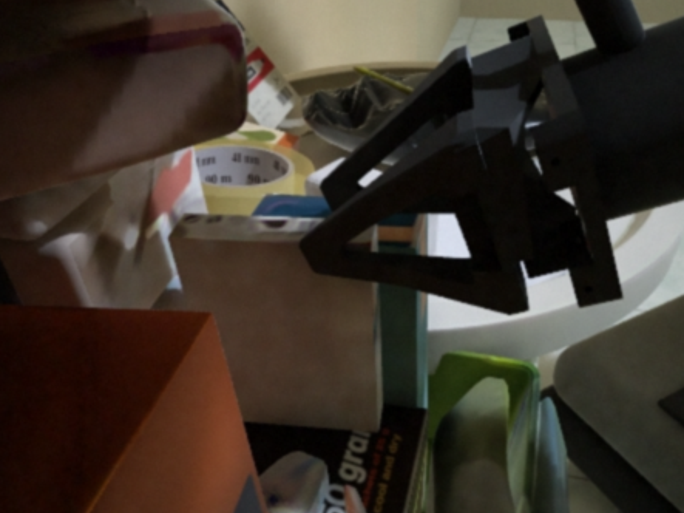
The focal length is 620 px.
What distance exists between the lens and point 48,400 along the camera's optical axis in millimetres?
115

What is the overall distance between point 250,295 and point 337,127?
0.284m

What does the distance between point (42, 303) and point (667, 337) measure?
742 mm

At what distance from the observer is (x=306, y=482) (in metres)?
0.267

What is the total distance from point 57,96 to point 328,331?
13.7 cm

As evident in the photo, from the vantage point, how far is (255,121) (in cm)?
57.0

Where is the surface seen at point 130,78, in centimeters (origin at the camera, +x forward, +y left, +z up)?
(19.2, 6.3, 5.3)

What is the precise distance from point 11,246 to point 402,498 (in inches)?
7.54

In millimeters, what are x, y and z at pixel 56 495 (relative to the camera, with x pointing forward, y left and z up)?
(96, 45, -37)

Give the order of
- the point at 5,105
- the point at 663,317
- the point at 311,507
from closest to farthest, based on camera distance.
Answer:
1. the point at 5,105
2. the point at 311,507
3. the point at 663,317

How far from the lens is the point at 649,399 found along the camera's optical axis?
0.682 metres

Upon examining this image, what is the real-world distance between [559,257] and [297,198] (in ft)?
0.465

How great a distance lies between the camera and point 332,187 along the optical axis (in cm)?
26.3

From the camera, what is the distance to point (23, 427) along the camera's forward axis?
11.0cm

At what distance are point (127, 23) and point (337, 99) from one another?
15.02 inches

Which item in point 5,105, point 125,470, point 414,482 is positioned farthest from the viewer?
point 414,482

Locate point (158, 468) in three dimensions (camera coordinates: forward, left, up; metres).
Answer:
(0.112, 0.033, -0.039)

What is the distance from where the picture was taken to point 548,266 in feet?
0.696

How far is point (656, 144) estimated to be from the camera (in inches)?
7.19

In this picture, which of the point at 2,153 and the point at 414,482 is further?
the point at 414,482

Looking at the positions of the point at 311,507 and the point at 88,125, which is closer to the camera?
the point at 88,125

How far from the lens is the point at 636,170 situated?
0.187m

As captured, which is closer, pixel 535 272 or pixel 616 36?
pixel 616 36
